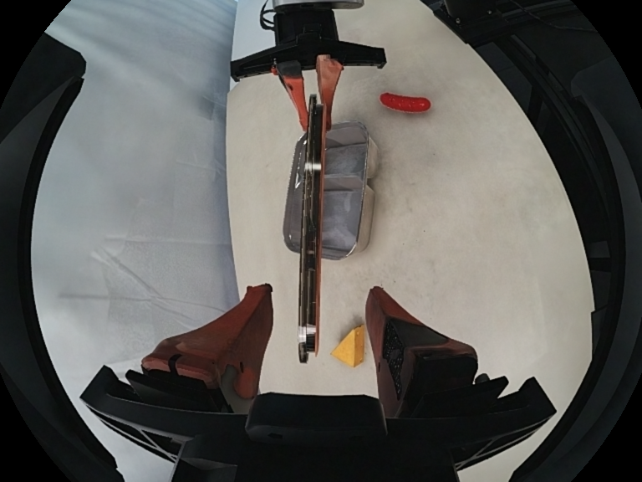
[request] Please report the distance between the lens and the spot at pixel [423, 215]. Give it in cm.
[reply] 32.9 cm
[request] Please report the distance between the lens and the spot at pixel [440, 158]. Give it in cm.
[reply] 31.4 cm
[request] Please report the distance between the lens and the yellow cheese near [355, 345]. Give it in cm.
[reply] 34.8 cm
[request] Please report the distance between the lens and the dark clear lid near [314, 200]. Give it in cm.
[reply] 15.4 cm
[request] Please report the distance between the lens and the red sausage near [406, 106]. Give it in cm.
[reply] 32.4 cm
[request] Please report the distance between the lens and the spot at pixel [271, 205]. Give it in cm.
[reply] 53.4 cm
